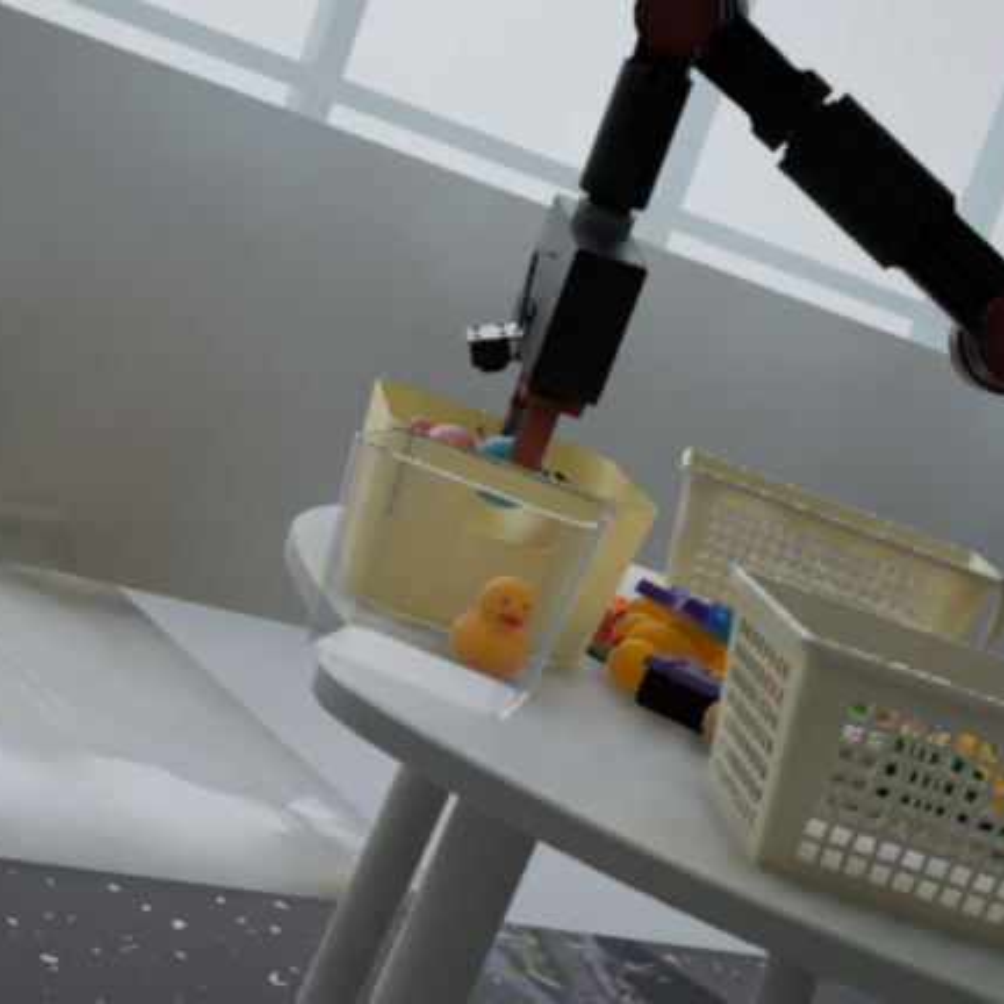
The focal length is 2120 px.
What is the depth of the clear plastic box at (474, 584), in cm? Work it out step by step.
Real span ≈ 12.1 cm
Opposite edges: (332, 527), (564, 620)
Apparent span = √((564 − 332)² + (620 − 527)²) = 250 px
Distance from the camera = focal length × real span ÷ apparent span = 2120 × 12.1 ÷ 250 = 102.6 cm
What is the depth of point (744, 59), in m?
1.26
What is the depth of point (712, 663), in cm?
122.6
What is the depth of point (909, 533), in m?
1.64
